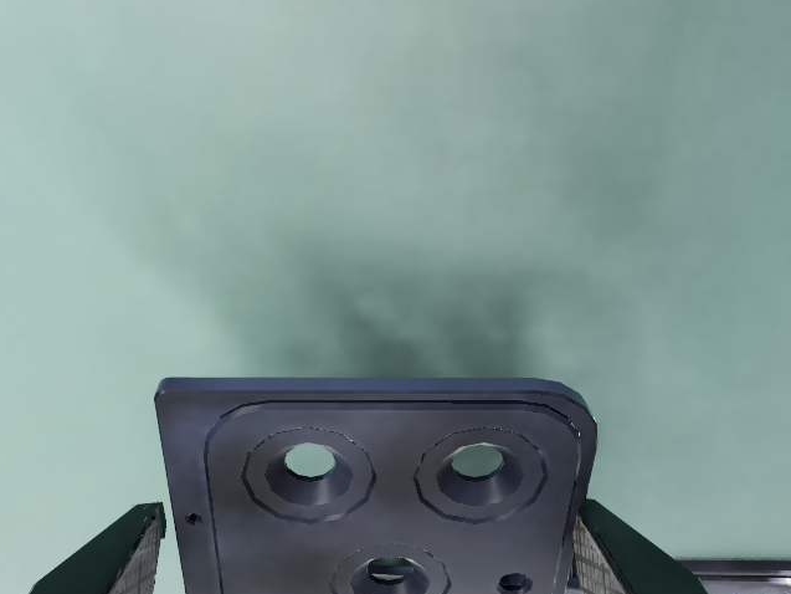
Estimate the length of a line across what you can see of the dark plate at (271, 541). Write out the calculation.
True size: about 4.9 cm
Edges: (177, 544), (572, 544)
Apparent size = 572 - 177 = 395 px
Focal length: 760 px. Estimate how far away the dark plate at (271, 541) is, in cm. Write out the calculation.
Distance = focal length * true size / apparent size = 760 * 4.9 / 395 = 9.4 cm
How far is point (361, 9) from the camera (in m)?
0.097
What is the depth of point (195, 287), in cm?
12.6
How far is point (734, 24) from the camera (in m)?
0.093
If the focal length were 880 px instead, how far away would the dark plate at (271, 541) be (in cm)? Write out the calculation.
Distance = focal length * true size / apparent size = 880 * 4.9 / 395 = 10.9 cm
